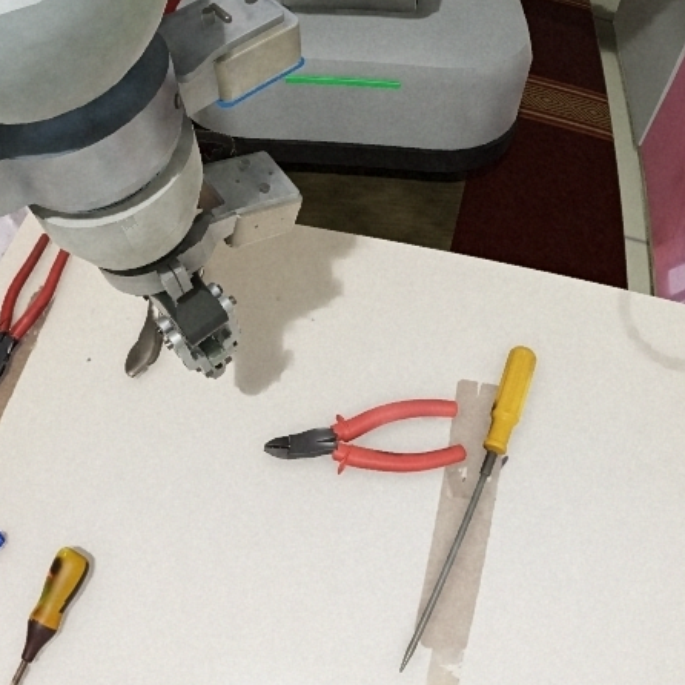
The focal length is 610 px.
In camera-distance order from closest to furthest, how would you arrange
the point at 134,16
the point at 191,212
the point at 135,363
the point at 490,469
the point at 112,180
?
the point at 134,16 < the point at 112,180 < the point at 191,212 < the point at 490,469 < the point at 135,363

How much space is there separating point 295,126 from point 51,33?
779 mm

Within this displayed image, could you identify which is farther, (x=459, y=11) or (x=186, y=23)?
(x=459, y=11)

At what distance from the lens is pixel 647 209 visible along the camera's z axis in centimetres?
101.7

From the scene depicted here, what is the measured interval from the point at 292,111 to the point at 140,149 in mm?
701

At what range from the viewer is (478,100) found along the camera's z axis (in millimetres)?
801

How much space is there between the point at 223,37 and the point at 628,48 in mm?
1286

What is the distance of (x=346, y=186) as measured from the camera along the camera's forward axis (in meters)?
0.972

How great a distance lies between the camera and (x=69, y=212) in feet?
0.692

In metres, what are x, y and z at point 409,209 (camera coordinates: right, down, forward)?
(0.107, -0.212, 0.951)

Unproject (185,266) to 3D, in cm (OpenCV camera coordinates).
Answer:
(-7.4, -3.6, 27.8)

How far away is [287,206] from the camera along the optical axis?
11.90 inches

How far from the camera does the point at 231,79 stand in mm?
216

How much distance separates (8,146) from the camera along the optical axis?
175mm

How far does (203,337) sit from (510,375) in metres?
0.273

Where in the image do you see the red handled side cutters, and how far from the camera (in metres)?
(347, 430), 0.461 metres

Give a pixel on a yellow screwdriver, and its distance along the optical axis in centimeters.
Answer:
(518, 367), 48.0 centimeters

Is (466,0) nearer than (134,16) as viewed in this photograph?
No

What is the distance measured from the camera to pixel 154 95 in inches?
7.16
